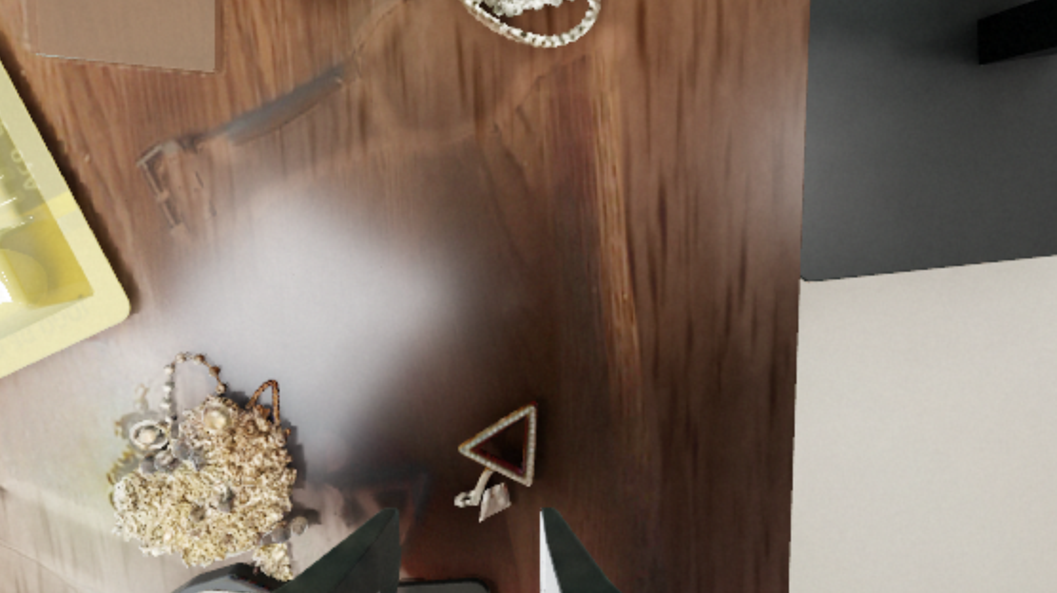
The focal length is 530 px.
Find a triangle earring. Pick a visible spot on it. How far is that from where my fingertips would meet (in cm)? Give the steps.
Where the fingertips would meet: pixel (470, 535), depth ≈ 10.7 cm
Triangle earring: pixel (499, 495), depth ≈ 14.7 cm
Forward = object depth - fingertip depth = 14.7 - 10.7 = 4.0 cm
Right of the fingertips ≈ 0.4 cm
Down from the fingertips ≈ 1.2 cm
Straight-line distance = √(forward² + right² + down²) = √(4.0² + 0.4² + 1.2²) = 4.2 cm
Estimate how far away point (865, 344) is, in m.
0.891
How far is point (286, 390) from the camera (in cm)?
15.2
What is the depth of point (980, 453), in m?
0.902
